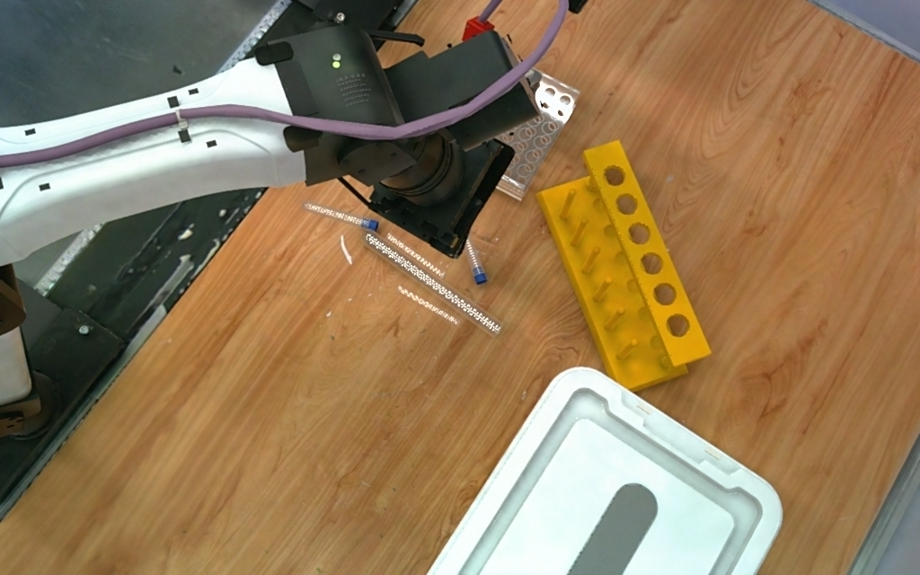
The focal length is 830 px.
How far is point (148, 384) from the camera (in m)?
0.840
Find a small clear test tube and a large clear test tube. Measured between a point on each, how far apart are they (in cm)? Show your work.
Small clear test tube: at (404, 294), depth: about 85.9 cm
Large clear test tube: at (443, 287), depth: about 85.4 cm
Gap in the image plane: about 4.1 cm
Depth gap = 85.9 - 85.4 = 0.5 cm
Distance = sqrt(gap in the image plane^2 + depth gap^2) = sqrt(4.1^2 + 0.5^2) = 4.1 cm
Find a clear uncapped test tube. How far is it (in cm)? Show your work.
Pixel: (414, 254)
Opposite edges: (387, 234), (446, 276)
Size in the image = sqrt((446 - 387)^2 + (276 - 234)^2) = 72 px
Real size: about 7.8 cm
Distance from the camera = focal length * real size / size in the image = 830 * 7.8 / 72 = 89.9 cm
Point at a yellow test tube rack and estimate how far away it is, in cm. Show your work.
Pixel: (578, 235)
Opposite edges: (579, 178), (666, 380)
Size in the image = sqrt((666 - 579)^2 + (380 - 178)^2) = 220 px
Real size: about 23.3 cm
Distance from the camera = focal length * real size / size in the image = 830 * 23.3 / 220 = 87.9 cm
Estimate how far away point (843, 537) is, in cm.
81.2
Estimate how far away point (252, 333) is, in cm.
85.7
